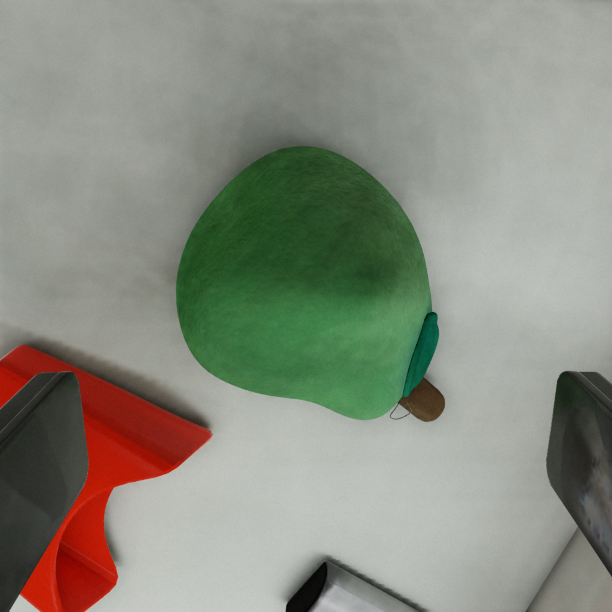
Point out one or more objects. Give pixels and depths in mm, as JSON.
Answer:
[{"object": "green pear", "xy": [351, 294], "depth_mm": 125}]

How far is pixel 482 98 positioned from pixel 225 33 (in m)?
0.076

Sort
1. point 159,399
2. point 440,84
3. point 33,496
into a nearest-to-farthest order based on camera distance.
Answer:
point 33,496 → point 440,84 → point 159,399

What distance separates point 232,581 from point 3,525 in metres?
0.168

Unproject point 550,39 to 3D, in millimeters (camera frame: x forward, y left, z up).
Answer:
(161, -69, 75)

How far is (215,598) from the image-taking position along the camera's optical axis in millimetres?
225

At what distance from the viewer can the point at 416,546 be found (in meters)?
0.217

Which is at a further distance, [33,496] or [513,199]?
[513,199]

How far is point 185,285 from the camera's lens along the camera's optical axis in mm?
133

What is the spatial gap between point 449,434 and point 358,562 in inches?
2.49

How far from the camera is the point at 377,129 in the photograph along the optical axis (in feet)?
0.555

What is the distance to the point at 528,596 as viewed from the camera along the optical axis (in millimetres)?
224

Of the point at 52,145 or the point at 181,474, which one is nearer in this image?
the point at 52,145

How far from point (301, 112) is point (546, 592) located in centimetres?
19.7

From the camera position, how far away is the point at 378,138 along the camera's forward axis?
0.170 meters

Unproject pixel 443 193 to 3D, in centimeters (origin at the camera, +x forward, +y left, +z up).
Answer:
(17.5, -4.2, 3.4)

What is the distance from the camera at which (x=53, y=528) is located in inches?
3.50

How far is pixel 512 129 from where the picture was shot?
16.9 cm
